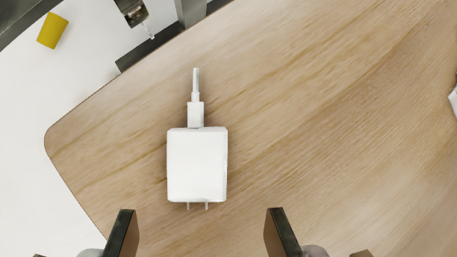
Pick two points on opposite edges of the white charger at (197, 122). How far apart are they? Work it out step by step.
True size: about 8.8 cm
Edges: (197, 67), (197, 201)
Size in pixels = 201 - 67 = 134 px
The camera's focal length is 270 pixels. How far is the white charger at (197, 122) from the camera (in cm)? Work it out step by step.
Depth = focal length * true size / size in pixels = 270 * 8.8 / 134 = 17.7 cm
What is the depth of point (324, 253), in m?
0.09
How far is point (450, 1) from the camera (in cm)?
19.5
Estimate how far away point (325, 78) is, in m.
0.19
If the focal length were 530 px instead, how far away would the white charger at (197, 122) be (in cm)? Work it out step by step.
Depth = focal length * true size / size in pixels = 530 * 8.8 / 134 = 34.8 cm
